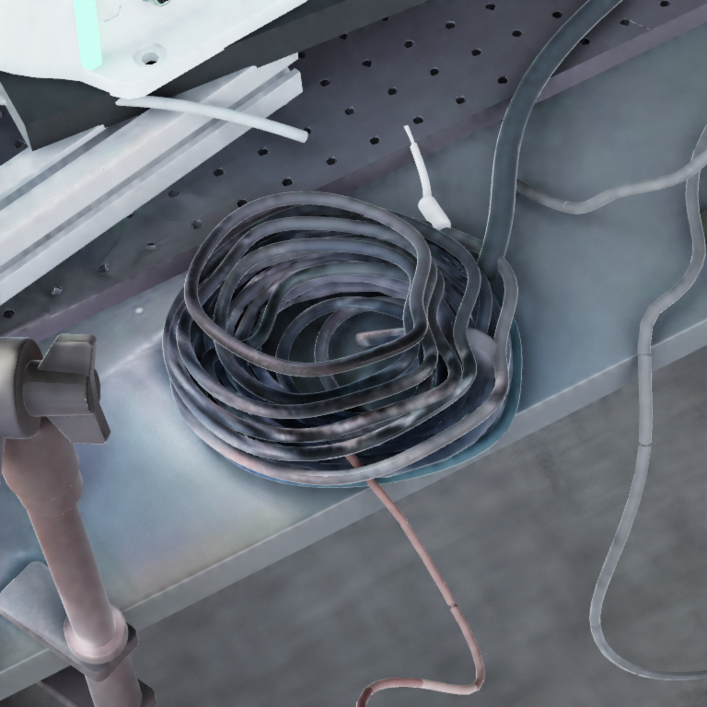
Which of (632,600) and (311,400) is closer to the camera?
(311,400)

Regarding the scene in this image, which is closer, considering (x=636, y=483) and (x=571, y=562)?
(x=636, y=483)

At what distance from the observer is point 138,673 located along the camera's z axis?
5.449 ft

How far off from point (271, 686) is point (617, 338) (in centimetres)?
81.5

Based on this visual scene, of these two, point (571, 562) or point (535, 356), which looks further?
point (571, 562)

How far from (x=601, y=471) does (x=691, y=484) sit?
0.266ft

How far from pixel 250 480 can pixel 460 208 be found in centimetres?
18.7

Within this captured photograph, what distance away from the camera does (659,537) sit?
1.707 m

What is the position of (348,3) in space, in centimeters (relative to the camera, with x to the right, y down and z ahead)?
(-0.3, -17.4, 96.5)

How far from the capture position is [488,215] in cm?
96.0

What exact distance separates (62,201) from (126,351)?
0.253 ft

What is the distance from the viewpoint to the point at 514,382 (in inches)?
34.88

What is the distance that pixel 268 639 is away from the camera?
167.2 centimetres

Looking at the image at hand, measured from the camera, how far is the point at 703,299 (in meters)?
0.917

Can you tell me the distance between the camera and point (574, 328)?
91.2 centimetres

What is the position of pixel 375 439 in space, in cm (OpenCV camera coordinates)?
(0.9, 3.7, 84.1)

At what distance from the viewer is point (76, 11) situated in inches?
35.76

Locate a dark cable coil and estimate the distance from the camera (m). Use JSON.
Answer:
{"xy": [378, 255], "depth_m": 0.908}
